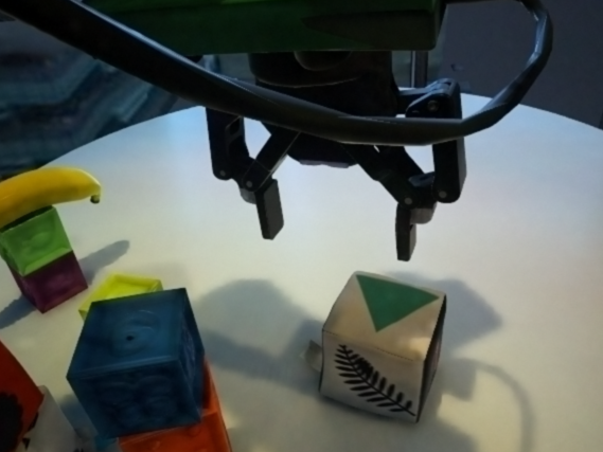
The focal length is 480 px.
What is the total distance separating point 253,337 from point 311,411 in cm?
9.9

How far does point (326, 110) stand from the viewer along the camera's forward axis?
0.087 meters

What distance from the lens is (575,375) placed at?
399 mm

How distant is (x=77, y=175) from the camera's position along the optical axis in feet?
1.638

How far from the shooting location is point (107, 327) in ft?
0.859

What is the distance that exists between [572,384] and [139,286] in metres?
0.386

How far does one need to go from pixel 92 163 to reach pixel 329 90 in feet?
2.250

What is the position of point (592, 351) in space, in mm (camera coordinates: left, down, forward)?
(-248, 108, 417)

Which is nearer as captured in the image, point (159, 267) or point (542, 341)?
point (542, 341)

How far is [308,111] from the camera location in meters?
0.083

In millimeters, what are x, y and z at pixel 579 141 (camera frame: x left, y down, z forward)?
(-425, -130, 746)

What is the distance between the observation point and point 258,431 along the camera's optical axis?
37.8 cm

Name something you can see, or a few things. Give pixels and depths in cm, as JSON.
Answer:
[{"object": "maroon block", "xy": [54, 291], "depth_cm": 51.5}, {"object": "dark blue block", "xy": [116, 356], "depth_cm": 24.4}, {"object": "yellow banana", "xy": [50, 185], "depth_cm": 47.2}]

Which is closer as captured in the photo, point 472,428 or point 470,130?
point 470,130

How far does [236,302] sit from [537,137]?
0.561 m

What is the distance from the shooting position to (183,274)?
54.9 cm

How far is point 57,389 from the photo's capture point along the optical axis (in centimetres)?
42.7
